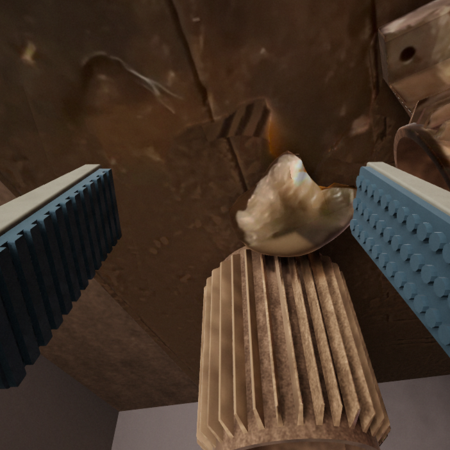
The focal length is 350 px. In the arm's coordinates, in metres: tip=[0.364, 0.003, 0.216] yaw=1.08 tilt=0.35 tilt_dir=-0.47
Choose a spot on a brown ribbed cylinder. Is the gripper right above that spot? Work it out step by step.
Brown ribbed cylinder: at (325, 422)
Spot straight below the gripper: (228, 21)
Gap right in the picture ≈ 0.068 m
Gap up in the picture ≈ -0.213 m
Picture right, in the arm's axes = (cos(yaw), sin(yaw)) = (cos(1.08), sin(1.08)) = (0.471, 0.882)
Picture up, in the arm's axes = (-sin(yaw), cos(yaw)) = (-0.882, 0.471)
Move = gap right × picture right + gap up × picture up = 0.068 × (0.471, 0.882) + (-0.213) × (-0.882, 0.471) = (0.220, -0.040) m
New position = tip + move = (0.364, 0.003) + (0.220, -0.040) = (0.584, -0.037) m
Distance to move = √(0.220² + (-0.040)²) = 0.224 m
Lined up (within 0.02 m)? 0.224 ≥ 0.02, so no
